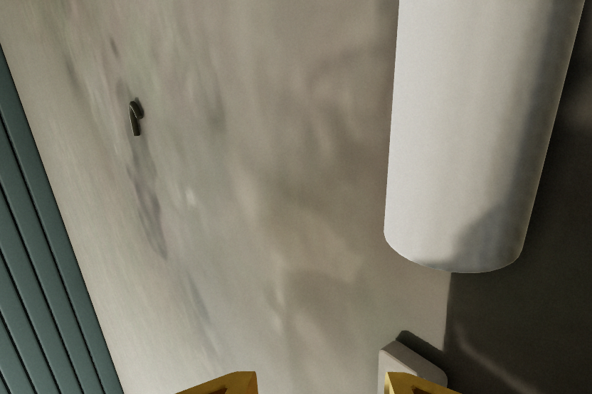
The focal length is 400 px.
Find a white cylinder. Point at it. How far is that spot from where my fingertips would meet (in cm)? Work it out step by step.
Where the fingertips would meet: pixel (320, 385), depth ≈ 9.0 cm
White cylinder: pixel (477, 131), depth ≈ 9.5 cm
Ahead = object depth − fingertip depth = 9.5 − 9.0 = 0.5 cm
Right of the fingertips ≈ 3.7 cm
Down from the fingertips ≈ -5.8 cm
Straight-line distance = √(ahead² + right² + down²) = √(0.5² + 3.7² + (-5.8)²) = 6.9 cm
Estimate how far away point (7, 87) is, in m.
1.51
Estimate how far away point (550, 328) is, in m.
0.14
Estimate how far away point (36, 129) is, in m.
1.40
